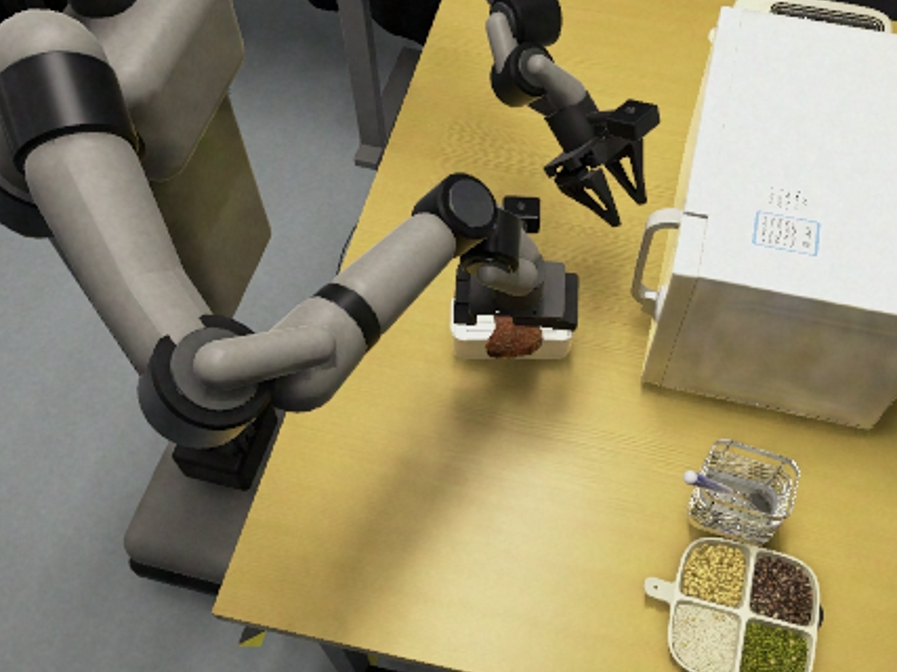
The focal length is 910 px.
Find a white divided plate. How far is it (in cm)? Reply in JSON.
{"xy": [753, 553], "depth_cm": 105.6}
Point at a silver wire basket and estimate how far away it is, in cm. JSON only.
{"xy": [755, 536], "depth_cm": 105.3}
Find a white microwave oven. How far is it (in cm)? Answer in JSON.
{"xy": [761, 223], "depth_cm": 98.3}
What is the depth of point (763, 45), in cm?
111.4
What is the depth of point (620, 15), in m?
1.51
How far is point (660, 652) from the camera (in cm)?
102.0
